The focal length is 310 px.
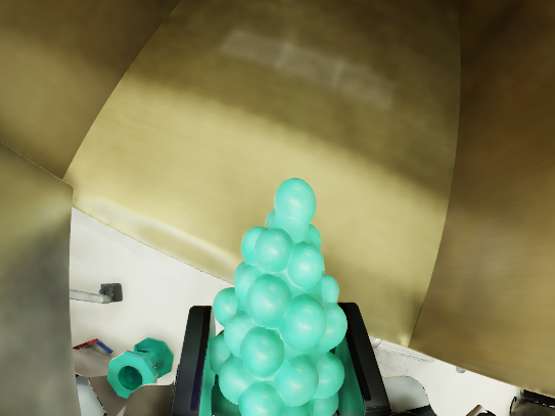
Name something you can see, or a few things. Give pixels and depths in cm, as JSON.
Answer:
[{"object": "bag", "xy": [524, 410], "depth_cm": 76.8}]

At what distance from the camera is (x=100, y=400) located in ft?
1.772

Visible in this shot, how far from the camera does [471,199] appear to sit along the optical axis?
17.0cm

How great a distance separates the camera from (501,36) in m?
0.165

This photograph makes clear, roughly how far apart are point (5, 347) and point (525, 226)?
25.0 centimetres

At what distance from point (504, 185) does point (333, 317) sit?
0.454 feet

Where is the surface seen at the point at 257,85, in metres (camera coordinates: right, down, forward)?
(-0.013, -0.086, 0.201)

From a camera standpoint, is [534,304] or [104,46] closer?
[534,304]

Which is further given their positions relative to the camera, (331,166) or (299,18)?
(299,18)

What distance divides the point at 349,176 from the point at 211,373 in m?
0.150

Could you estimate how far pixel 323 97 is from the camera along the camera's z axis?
0.672ft

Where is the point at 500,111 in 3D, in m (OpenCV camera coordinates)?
(0.149, -0.062, 0.158)

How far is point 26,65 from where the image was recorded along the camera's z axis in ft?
0.341

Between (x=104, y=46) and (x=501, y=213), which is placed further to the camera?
(x=104, y=46)

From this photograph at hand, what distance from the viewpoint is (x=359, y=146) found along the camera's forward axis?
0.199m

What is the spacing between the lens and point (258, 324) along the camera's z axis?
6.8cm

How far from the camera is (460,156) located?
0.200m

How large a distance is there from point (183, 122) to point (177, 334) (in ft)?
2.699
